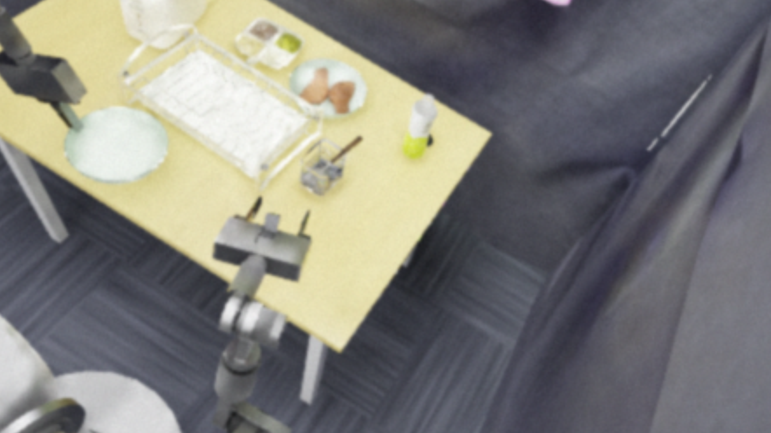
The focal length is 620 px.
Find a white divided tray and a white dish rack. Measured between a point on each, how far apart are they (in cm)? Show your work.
White divided tray: at (269, 51), depth ≈ 171.8 cm
White dish rack: at (208, 42), depth ≈ 160.5 cm
Offset across the image ≈ 13.1 cm
Depth offset = 171.8 − 160.5 = 11.3 cm
Straight-line distance = √(offset across the image² + depth offset²) = √(13.1² + 11.3²) = 17.3 cm
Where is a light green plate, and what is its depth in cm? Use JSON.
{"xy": [115, 152], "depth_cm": 139.1}
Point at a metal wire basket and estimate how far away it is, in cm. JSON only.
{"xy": [321, 187], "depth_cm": 153.7}
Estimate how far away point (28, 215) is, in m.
2.122
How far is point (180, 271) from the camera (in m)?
2.145
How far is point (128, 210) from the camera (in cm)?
140.2
